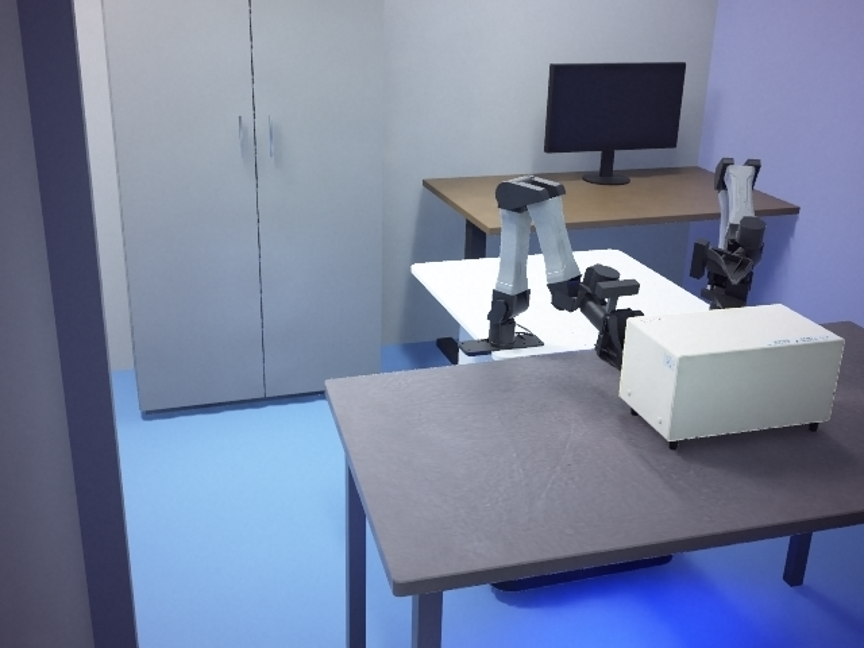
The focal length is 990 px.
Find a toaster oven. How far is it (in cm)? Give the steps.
Pixel: (678, 389)
Edges: (619, 386), (839, 367)
Size in the image = sqrt((839 - 619)^2 + (386 - 367)^2) = 221 px
True size: about 41.8 cm
Depth = focal length * true size / size in the image = 990 * 41.8 / 221 = 187.2 cm
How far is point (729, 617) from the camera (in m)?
2.61
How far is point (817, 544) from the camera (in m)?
2.94
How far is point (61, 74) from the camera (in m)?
0.99
